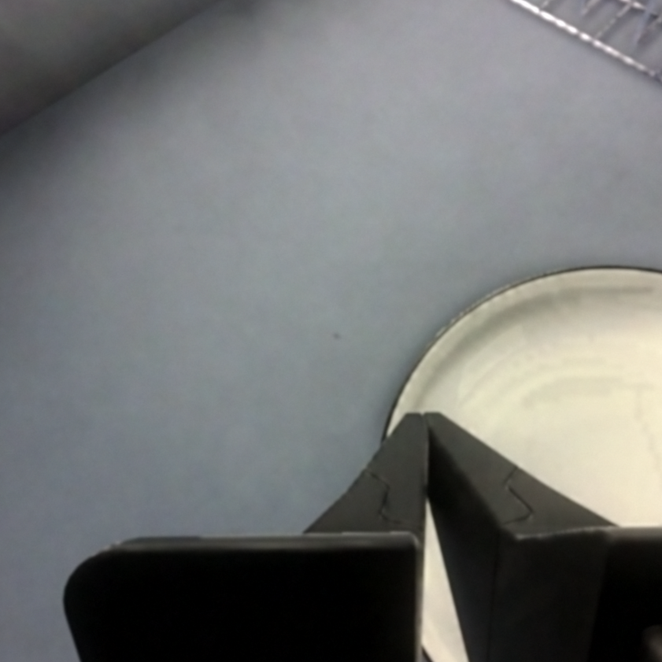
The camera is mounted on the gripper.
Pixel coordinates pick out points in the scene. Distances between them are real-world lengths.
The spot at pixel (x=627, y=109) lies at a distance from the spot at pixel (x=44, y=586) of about 0.373 m.
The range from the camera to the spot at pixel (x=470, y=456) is 0.077 m.
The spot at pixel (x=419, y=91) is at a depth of 0.253 m.
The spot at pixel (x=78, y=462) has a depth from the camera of 0.240 m.
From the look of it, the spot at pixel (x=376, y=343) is 0.218 m from the camera.
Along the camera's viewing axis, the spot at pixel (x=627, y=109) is 0.220 m out.
